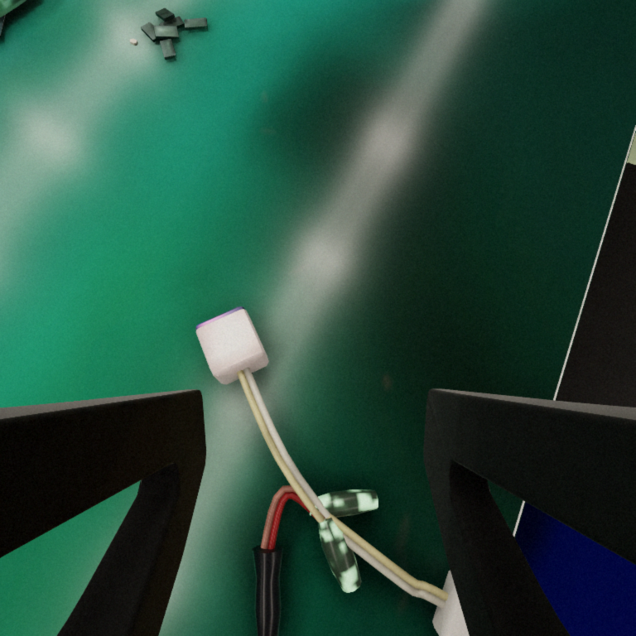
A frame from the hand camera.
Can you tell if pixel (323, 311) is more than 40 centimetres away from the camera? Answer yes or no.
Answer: No
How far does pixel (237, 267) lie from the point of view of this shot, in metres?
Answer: Looks like 0.170 metres.
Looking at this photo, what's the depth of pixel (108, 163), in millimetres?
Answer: It's about 184 millimetres away.
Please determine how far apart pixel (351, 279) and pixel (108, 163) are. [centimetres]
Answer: Roughly 11.7 centimetres in a straight line.
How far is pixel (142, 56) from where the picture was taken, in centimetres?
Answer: Roughly 20.3 centimetres from the viewpoint.
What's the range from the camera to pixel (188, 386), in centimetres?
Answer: 15.5 centimetres from the camera.
